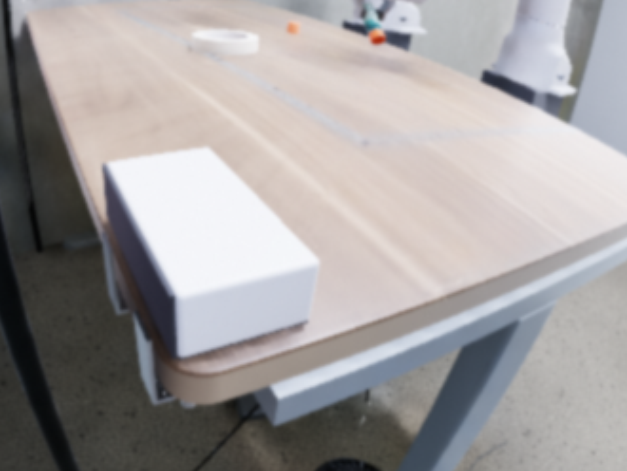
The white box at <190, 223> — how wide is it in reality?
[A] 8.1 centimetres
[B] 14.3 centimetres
[A] 8.1 centimetres
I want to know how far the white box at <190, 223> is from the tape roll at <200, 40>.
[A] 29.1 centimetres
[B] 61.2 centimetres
[B] 61.2 centimetres
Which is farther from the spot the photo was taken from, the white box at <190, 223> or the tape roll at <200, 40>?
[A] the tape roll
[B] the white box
[A] the tape roll
